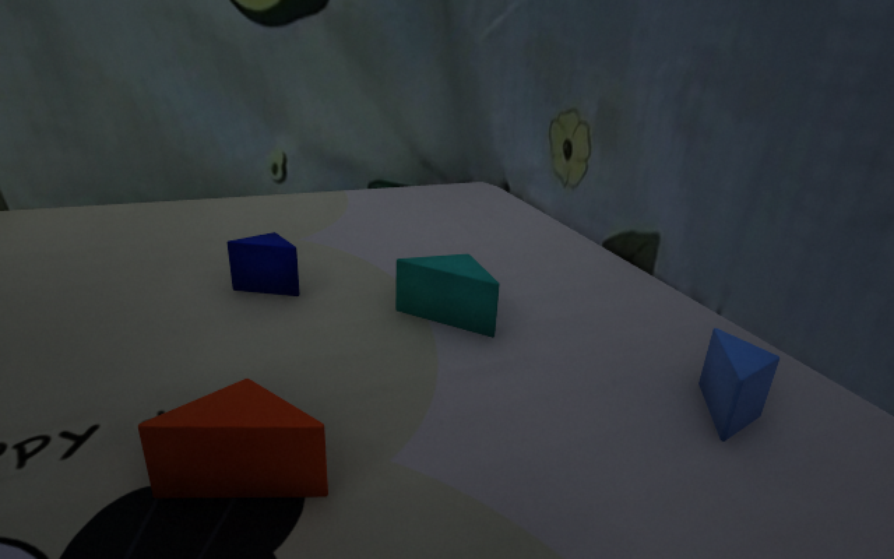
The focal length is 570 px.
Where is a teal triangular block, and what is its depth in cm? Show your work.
Location: (458, 280)
Opposite edges: (443, 323), (450, 254)
Span in the image = √((450 - 443)² + (323 - 254)²) = 69 px
Physical span ≈ 3.5 cm
Depth = focal length · physical span / span in the image = 570 · 3.5 / 69 = 28.9 cm
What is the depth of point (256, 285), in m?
0.306
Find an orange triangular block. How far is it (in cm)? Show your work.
Location: (197, 445)
Opposite edges: (141, 439), (325, 437)
Span in the image = √((325 - 141)² + (439 - 437)²) = 184 px
Physical span ≈ 5.3 cm
Depth = focal length · physical span / span in the image = 570 · 5.3 / 184 = 16.4 cm
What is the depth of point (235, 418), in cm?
16.9
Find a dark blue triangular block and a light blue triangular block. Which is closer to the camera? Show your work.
Dark blue triangular block: pixel (250, 266), depth ≈ 30.1 cm
Light blue triangular block: pixel (755, 368), depth ≈ 20.8 cm
Depths: 20.8 < 30.1
Closer to the camera: light blue triangular block
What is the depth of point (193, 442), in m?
0.168
